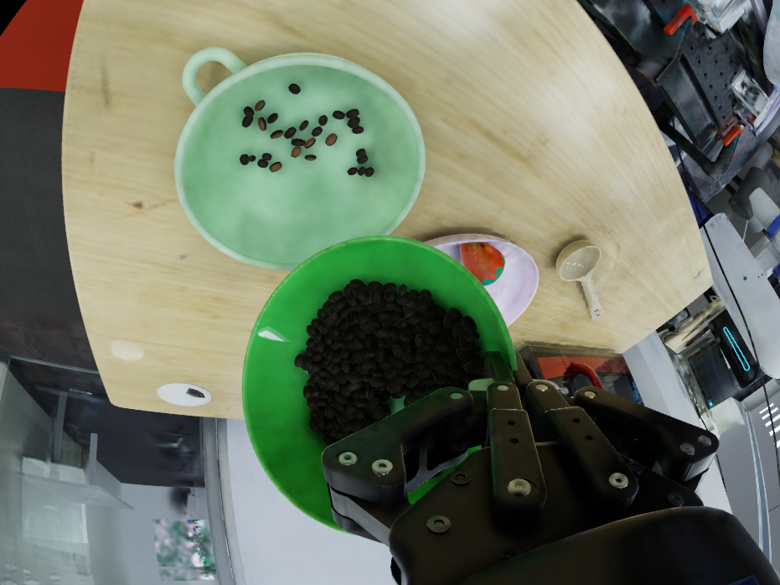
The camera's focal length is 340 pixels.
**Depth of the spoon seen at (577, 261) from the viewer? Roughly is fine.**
The range from the camera to the spoon is 17 inches.

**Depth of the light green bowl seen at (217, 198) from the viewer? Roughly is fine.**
The range from the camera to the light green bowl seen at (217, 198) is 8 inches.

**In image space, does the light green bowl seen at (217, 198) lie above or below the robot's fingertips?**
In the image, the light green bowl seen at (217, 198) is above the robot's fingertips.

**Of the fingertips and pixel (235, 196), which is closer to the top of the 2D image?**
Pixel (235, 196) is nearer the top of the 2D image than the fingertips.

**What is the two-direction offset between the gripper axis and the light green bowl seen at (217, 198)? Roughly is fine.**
Aligning the claw with the light green bowl seen at (217, 198) in the end effector's frame takes 7 inches to the left and 4 inches up.

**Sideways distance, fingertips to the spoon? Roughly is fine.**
Compared with the fingertips, the spoon sits off to the side by 6 inches to the right.

